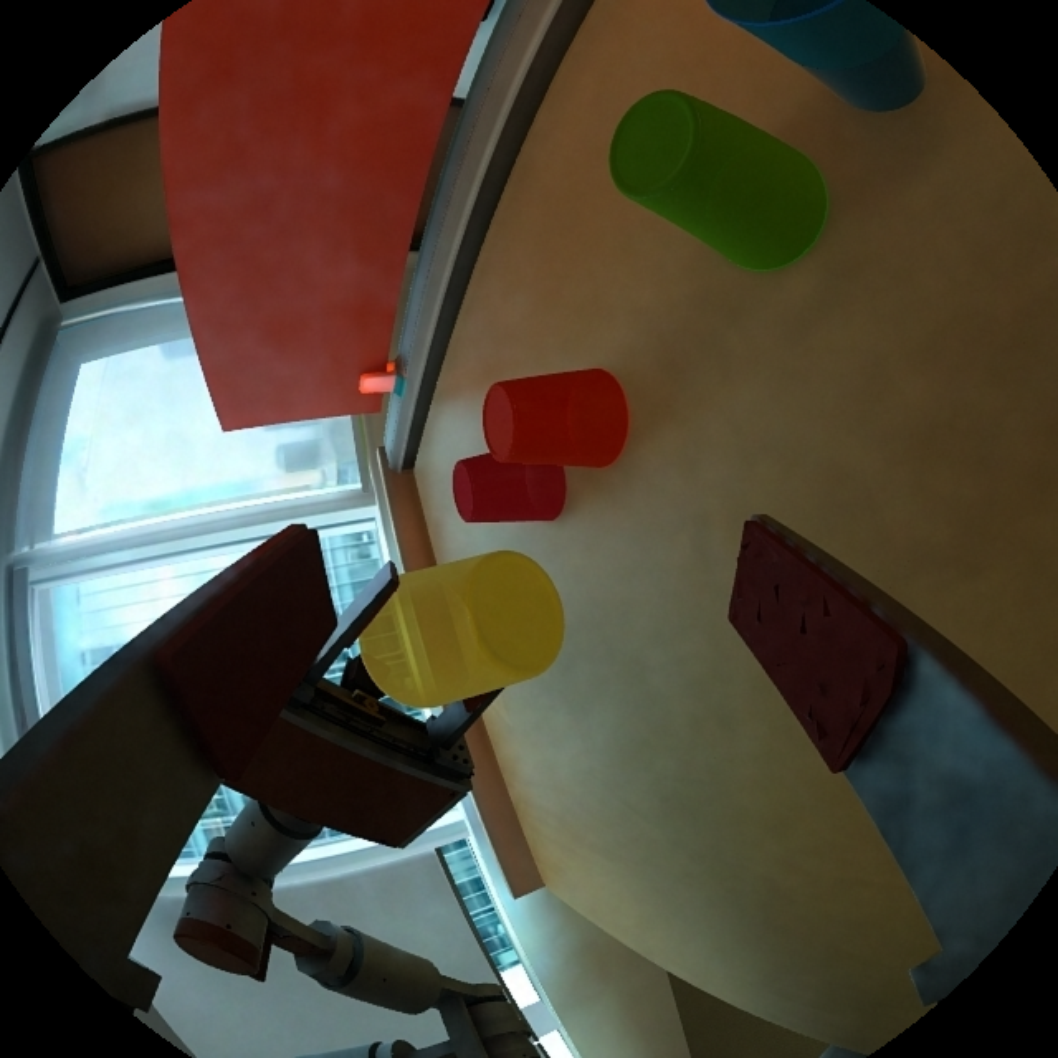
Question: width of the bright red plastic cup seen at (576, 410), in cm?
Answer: Somewhere near 6.2 cm.

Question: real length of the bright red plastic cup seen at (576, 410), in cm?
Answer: close to 10.1 cm

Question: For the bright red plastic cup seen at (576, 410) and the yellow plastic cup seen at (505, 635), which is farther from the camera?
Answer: The bright red plastic cup is the farther one.

